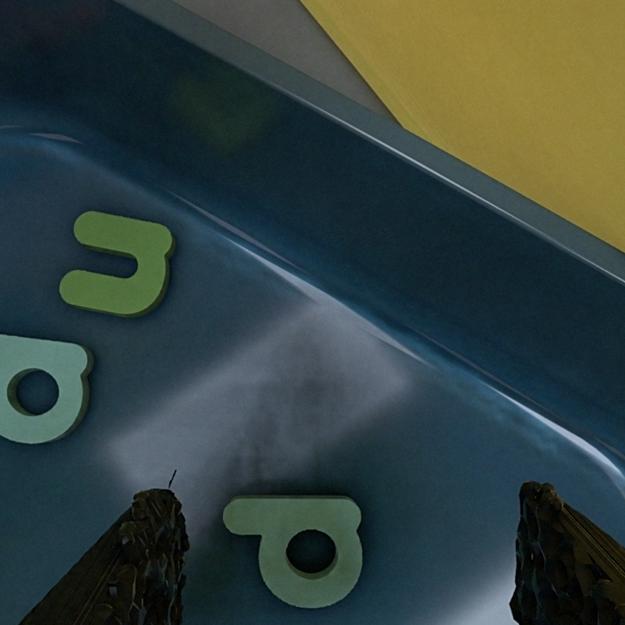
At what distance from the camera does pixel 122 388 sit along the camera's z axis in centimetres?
17.3

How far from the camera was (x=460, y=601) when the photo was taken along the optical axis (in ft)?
0.56

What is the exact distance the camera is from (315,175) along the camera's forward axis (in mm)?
142

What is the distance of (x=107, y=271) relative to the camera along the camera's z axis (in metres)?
0.18

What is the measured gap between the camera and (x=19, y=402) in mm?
171

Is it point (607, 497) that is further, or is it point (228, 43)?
point (607, 497)

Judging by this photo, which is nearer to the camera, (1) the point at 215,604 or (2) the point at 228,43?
(2) the point at 228,43

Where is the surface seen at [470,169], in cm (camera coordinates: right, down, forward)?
(2.7, -2.5, 12.1)

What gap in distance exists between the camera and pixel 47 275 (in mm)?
176

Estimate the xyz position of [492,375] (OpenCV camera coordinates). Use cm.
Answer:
(4.5, 1.6, 17.7)

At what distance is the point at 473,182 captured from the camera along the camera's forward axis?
0.397 feet

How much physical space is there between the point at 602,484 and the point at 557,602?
10.1 cm

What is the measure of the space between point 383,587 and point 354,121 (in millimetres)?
111

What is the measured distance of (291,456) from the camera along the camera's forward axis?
0.17m

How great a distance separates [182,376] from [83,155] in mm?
62

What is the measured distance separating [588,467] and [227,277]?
0.10 metres

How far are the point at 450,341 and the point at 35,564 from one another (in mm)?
113

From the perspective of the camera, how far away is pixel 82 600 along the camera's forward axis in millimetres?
68

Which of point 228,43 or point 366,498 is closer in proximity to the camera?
point 228,43

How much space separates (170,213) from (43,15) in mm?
55

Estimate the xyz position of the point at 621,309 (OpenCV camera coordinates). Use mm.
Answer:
(55, -1, 127)
